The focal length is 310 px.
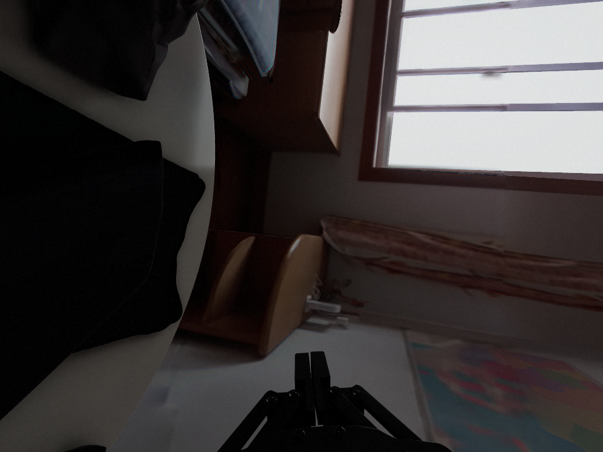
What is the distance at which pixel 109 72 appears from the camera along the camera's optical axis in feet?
0.976

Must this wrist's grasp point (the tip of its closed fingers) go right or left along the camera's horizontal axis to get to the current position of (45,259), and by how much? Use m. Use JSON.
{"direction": "left", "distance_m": 0.205}

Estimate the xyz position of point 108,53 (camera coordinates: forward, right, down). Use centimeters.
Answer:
(28.5, -18.0, -16.0)

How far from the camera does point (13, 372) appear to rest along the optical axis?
0.744ft

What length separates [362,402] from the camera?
132 mm

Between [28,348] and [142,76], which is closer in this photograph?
[28,348]

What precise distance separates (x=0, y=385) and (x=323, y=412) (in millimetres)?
245

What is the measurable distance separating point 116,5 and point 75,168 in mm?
144

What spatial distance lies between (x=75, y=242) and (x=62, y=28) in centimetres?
17.7

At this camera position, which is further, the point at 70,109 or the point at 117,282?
the point at 117,282

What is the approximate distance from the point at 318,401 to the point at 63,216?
0.248 metres

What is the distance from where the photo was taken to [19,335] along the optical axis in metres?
0.228

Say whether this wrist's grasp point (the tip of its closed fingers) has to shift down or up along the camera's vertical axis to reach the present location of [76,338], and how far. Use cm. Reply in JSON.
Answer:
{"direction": "down", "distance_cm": 2.5}

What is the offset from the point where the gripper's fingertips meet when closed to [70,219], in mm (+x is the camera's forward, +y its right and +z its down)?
(85, -197, -80)

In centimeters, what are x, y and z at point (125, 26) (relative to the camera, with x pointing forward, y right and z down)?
(27.8, -16.0, -18.1)

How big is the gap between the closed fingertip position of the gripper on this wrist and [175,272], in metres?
0.313

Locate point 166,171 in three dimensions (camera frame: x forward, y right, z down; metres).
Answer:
(0.395, -0.173, -0.070)

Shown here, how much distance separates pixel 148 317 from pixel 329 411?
32.8cm

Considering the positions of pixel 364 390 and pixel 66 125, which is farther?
pixel 66 125

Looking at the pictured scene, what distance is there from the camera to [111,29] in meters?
0.275

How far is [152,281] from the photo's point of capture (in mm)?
387

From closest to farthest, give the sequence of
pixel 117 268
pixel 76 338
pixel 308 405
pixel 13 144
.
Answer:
pixel 308 405 → pixel 13 144 → pixel 76 338 → pixel 117 268

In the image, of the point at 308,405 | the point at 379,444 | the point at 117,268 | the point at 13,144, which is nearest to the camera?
the point at 379,444

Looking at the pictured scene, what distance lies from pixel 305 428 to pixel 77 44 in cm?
33.8

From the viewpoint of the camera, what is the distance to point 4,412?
224 mm

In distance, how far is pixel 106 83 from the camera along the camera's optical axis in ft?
0.995

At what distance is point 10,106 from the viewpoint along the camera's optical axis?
9.08 inches
